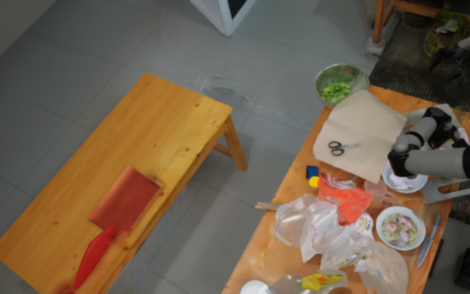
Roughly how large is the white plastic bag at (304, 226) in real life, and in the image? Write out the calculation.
True size ~ 20.8 cm
Edge pixels: (287, 244), (328, 202)
Size in the image = sqrt((328 - 287)**2 + (244 - 202)**2) = 59 px
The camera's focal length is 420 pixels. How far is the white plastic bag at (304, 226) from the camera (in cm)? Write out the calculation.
Distance from the camera = focal length * true size / size in the image = 420 * 20.8 / 59 = 148.1 cm
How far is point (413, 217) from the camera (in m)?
1.484
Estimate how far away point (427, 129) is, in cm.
131.0
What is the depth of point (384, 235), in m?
1.470
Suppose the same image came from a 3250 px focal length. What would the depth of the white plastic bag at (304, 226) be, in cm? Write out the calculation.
Distance from the camera = focal length * true size / size in the image = 3250 * 20.8 / 59 = 1145.8 cm
